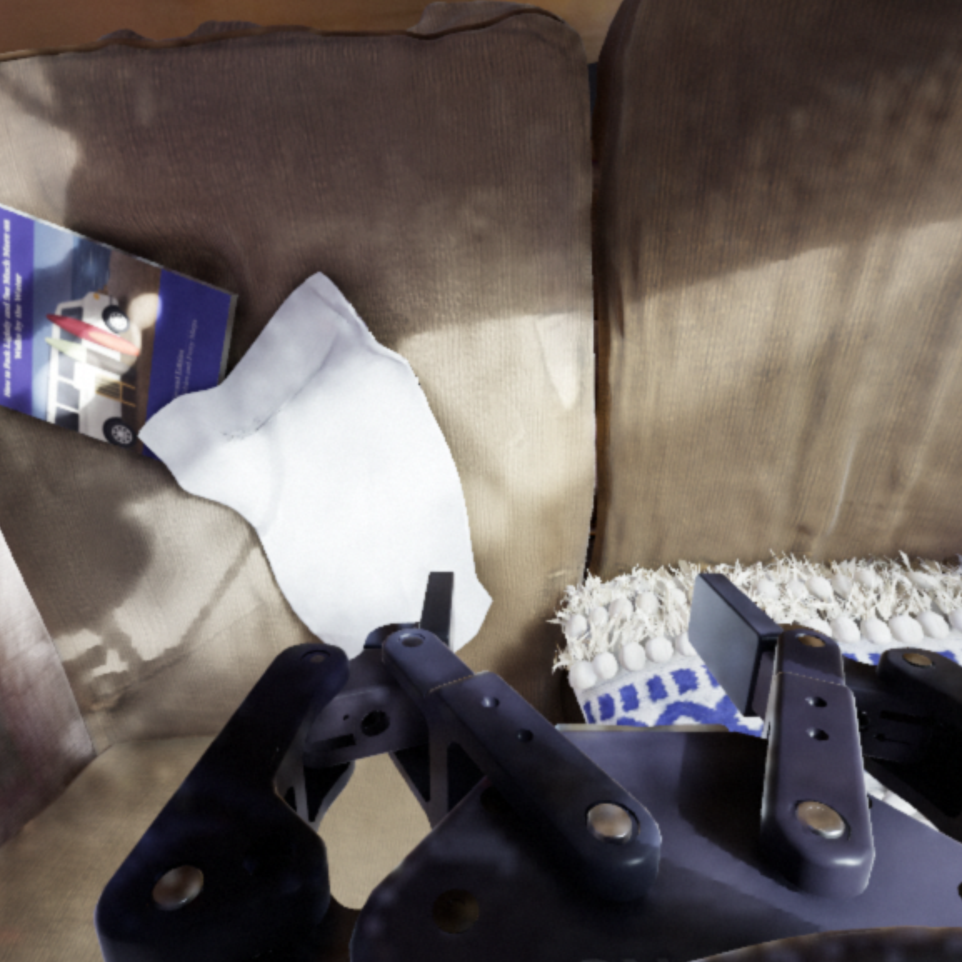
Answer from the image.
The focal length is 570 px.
Along the approach direction, how far must the gripper still advance to reach the white cloth at (x=290, y=459)?
=> 12.4 inches.
How far left/right, up/down and in/out from the fingertips is pixel (x=185, y=140)?
=> 8.5 inches left; 7.7 inches up; 11.4 inches forward.
Can you tell me the distance from the gripper's fingers to pixel (x=300, y=474)?
=> 14.2 inches.
What lateral offset do the fingertips have to make up to be aligned with the white cloth at (x=290, y=459)?
=> 7.0 inches left.
